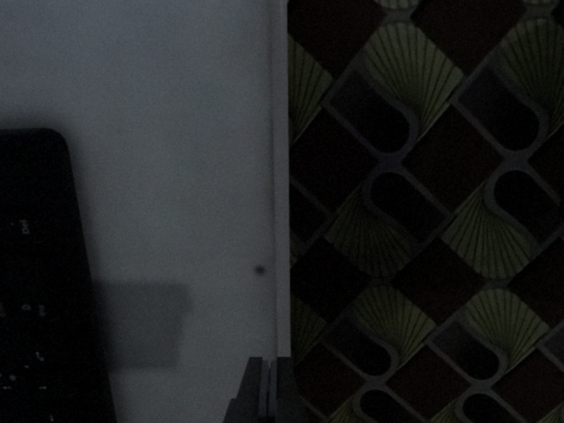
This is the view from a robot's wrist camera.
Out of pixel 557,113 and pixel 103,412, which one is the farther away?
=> pixel 557,113
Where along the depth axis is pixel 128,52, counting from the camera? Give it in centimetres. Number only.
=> 22.7
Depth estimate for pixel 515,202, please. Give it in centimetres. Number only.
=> 116.7
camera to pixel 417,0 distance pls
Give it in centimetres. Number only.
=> 103.2
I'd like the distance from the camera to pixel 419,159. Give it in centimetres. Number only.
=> 114.7
